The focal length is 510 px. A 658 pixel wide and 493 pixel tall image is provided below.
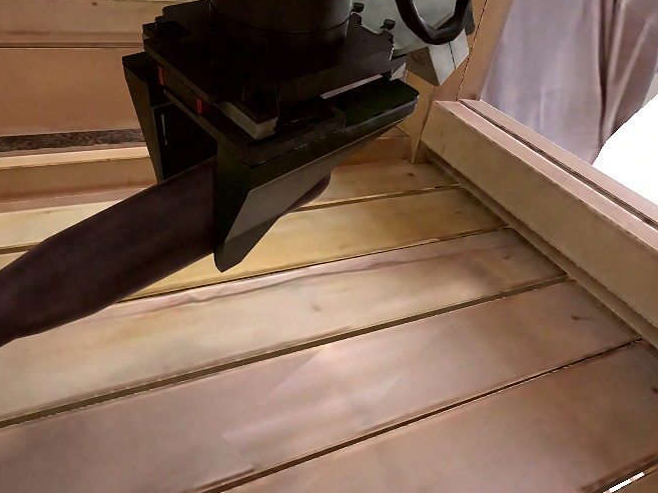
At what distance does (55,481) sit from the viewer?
25.5 cm

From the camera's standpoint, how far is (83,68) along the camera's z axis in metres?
0.77

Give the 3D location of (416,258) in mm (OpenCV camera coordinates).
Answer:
(77, 11, 454)

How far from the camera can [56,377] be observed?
0.30m

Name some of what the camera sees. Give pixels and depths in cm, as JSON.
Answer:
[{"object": "chisel", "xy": [162, 219], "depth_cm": 22.1}]

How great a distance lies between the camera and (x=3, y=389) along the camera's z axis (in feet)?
0.96

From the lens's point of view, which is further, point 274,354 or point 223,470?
point 274,354

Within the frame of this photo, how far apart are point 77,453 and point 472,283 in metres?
0.32

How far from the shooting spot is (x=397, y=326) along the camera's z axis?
38.2 cm

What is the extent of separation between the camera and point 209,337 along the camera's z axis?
1.137ft

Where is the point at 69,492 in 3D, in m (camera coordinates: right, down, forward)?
(-0.132, 0.125, 0.252)

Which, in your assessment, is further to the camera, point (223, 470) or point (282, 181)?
point (223, 470)

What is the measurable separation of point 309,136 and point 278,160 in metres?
0.02

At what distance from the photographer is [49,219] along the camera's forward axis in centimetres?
42.3

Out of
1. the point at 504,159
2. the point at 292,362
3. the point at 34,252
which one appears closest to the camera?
the point at 34,252

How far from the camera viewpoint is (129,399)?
29.9 cm

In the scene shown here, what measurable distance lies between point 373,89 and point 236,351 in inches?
7.69

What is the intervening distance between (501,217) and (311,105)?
368 mm
